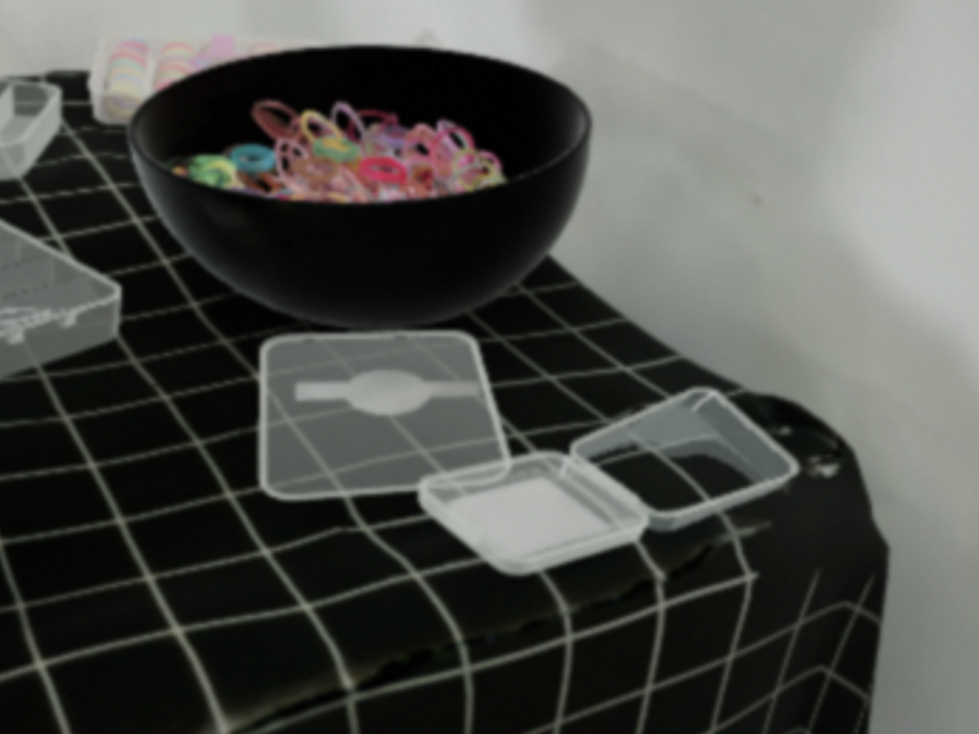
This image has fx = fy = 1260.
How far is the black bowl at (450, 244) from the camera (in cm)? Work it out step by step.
Physical size ≈ 16.0 cm
Opposite edges: (143, 187), (583, 187)
Size in pixels = 583 − 143 = 440 px
Distance = focal length × physical size / size in pixels = 1260 × 16.0 / 440 = 45.8 cm
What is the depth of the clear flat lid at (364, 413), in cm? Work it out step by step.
Physical size ≈ 8.3 cm
Opposite edges: (259, 417), (495, 410)
Size in pixels = √((495 − 259)² + (417 − 410)²) = 236 px
Distance = focal length × physical size / size in pixels = 1260 × 8.3 / 236 = 44.3 cm
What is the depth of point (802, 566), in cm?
41.6
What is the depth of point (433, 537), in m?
0.392
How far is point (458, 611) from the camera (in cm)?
35.7
